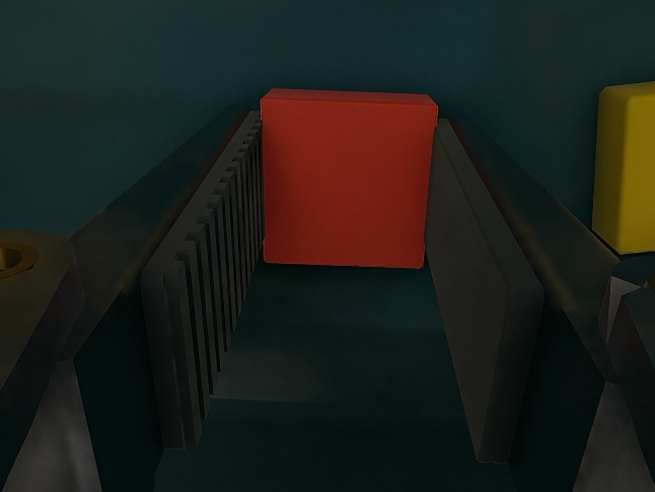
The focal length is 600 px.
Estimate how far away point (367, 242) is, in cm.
10.8
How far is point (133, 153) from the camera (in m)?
0.114
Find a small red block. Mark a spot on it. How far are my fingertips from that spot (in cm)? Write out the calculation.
Where the fingertips would meet: at (346, 170), depth ≈ 10.9 cm
Small red block: at (366, 174), depth ≈ 10.2 cm
Ahead = object depth - fingertip depth = 10.2 - 10.9 = -0.7 cm
Right of the fingertips ≈ 0.3 cm
Down from the fingertips ≈ 0.2 cm
Total distance = √(ahead² + right² + down²) = √((-0.7)² + 0.3² + 0.2²) = 0.8 cm
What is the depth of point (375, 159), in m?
0.101
